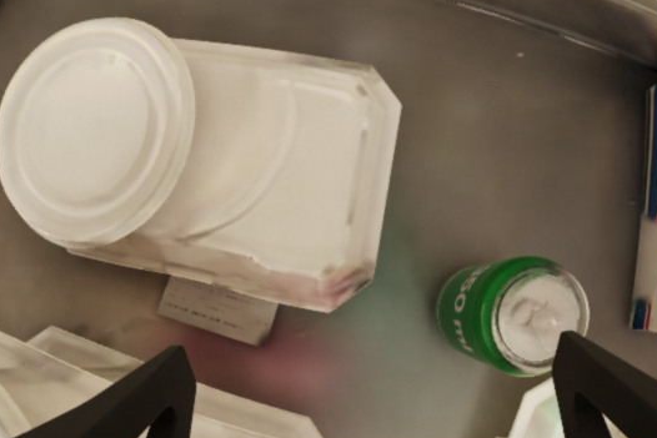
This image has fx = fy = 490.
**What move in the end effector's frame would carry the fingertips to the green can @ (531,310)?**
Go 3.2 inches right, 2.8 inches down and 4.1 inches forward.

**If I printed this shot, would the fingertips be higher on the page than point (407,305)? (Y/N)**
N.

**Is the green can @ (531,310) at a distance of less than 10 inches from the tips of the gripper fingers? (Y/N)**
Y

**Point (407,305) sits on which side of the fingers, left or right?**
It's right for point (407,305).

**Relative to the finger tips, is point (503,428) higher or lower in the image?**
Point (503,428) is lower in the image.

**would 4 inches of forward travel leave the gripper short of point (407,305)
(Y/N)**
Y

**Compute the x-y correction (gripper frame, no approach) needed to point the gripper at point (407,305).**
To line the gripper up with point (407,305) in its own frame, it should move 1.1 inches right and 5.5 inches down.

